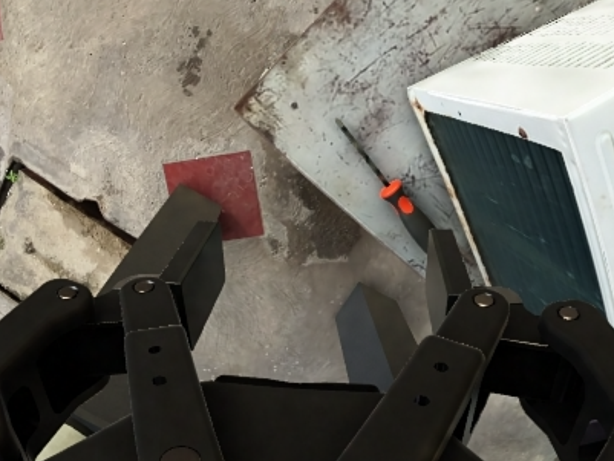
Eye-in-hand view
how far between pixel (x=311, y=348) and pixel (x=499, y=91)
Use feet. ~4.2 ft
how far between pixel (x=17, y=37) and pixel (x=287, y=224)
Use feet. ~3.0 ft
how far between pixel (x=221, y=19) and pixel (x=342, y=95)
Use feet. ~2.8 ft
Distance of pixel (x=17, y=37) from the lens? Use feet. ~4.1 ft
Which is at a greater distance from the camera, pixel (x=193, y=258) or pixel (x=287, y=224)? pixel (x=287, y=224)
